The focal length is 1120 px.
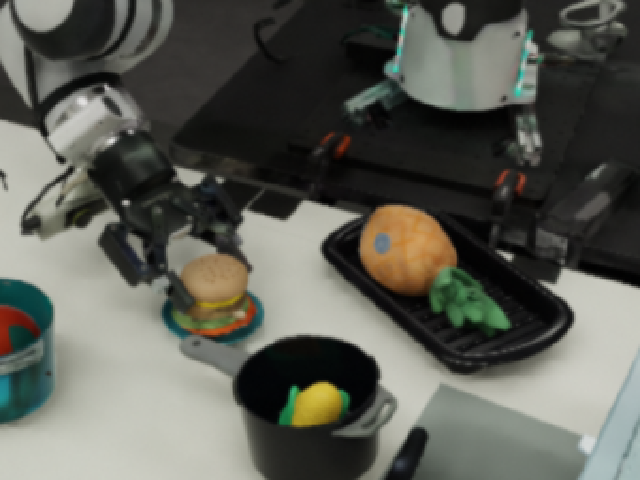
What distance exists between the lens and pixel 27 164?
1.315 meters

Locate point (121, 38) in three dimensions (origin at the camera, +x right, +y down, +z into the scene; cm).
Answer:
(-17.9, -18.3, 100.2)

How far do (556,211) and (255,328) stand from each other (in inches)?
14.10

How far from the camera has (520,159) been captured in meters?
1.332

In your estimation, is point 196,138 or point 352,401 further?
point 196,138

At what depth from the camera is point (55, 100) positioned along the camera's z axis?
41.10 inches

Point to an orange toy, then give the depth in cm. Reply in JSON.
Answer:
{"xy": [422, 255], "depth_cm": 108.9}

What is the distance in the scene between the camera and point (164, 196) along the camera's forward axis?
106.5 centimetres

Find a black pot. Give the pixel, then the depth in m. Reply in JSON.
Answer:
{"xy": [302, 362], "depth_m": 0.954}

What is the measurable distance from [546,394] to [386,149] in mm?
422

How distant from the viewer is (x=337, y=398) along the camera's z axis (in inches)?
35.13

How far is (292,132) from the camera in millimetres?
1401

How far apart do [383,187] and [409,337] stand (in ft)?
0.875

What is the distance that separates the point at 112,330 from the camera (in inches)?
41.97

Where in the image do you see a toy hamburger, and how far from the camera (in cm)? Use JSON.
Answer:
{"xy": [208, 279], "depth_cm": 102.7}

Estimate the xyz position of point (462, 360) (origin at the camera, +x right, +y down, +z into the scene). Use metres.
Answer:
(0.125, 0.107, 1.020)

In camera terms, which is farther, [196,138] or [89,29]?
[196,138]

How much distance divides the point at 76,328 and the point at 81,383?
81mm

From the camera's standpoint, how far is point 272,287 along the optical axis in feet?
3.743
